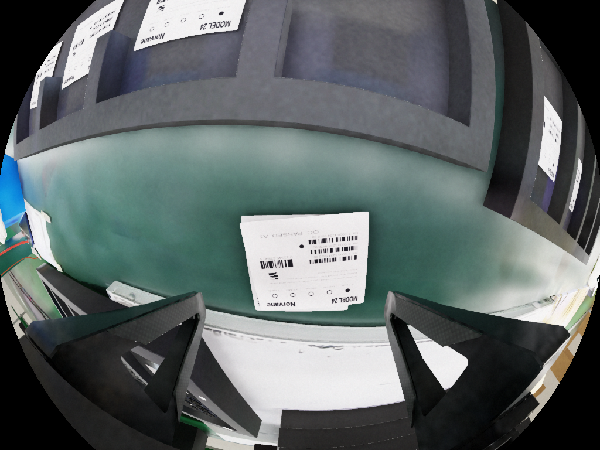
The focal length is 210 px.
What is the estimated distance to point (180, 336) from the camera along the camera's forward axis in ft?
0.241

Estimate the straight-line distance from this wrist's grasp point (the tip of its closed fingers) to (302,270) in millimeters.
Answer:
45

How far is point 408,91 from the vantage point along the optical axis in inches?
3.49

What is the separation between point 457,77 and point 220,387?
0.910ft

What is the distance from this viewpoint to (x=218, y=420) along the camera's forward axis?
0.592 ft

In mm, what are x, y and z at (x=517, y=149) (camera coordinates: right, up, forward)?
(152, 53, 82)

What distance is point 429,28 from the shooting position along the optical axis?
7.0 cm

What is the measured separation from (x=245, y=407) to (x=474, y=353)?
237mm

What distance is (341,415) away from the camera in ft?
0.689

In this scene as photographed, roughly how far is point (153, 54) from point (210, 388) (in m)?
0.239

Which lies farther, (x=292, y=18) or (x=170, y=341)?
(x=170, y=341)

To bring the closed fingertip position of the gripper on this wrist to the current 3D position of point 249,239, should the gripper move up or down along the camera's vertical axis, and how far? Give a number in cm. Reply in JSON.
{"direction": "up", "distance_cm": 3.1}

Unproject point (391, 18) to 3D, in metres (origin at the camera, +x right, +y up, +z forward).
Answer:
(0.053, 0.120, 0.071)

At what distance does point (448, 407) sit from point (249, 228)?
130 millimetres

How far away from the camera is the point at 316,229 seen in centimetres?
12.4

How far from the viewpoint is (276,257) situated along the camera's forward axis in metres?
0.132

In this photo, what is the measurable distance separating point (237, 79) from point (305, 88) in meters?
0.029

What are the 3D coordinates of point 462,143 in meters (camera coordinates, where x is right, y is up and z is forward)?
(0.082, 0.041, 0.078)

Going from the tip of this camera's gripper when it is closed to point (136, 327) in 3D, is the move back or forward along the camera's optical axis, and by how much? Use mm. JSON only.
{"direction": "back", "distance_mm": 49}

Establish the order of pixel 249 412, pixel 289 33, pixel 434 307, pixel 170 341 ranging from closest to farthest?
pixel 434 307
pixel 289 33
pixel 170 341
pixel 249 412

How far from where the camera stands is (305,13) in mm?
73

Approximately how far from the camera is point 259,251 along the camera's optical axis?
13.0 cm

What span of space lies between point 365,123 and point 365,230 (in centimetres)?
6.6

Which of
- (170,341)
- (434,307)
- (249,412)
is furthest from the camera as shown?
(249,412)

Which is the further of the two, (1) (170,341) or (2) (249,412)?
(2) (249,412)

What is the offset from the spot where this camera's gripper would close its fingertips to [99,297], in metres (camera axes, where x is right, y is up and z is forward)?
(-0.209, -0.036, 0.047)

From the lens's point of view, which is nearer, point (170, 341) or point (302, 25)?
point (302, 25)
